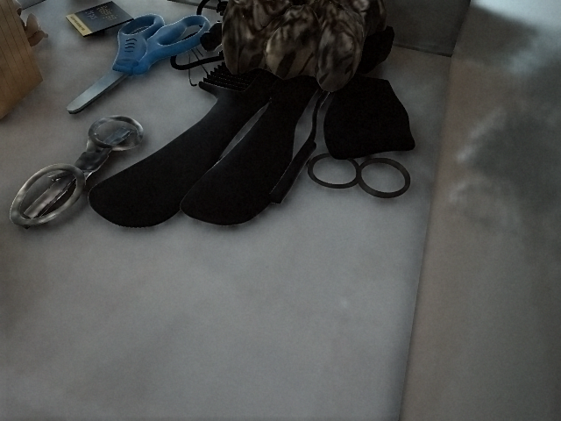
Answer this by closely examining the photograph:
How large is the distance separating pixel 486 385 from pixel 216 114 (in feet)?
0.625

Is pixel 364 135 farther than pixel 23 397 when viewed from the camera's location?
Yes

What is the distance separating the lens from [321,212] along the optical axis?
0.185m

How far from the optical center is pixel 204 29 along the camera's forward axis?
0.293 meters

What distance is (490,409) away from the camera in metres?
0.063

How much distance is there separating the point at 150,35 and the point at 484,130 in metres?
0.245

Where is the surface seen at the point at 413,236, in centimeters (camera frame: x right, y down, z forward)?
(5.7, 1.1, 17.8)

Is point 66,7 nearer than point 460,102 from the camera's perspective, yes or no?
No

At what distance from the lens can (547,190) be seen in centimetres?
6.6

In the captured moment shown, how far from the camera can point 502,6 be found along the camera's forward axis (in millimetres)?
157

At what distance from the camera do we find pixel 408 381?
0.127 meters

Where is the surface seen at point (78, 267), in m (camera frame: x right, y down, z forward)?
(-0.076, 0.022, 0.157)

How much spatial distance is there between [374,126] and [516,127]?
13.2 centimetres

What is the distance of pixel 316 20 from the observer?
0.228 m

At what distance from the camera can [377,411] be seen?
126 millimetres

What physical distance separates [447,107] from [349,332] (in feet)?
0.515

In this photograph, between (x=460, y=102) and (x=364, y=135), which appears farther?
(x=364, y=135)
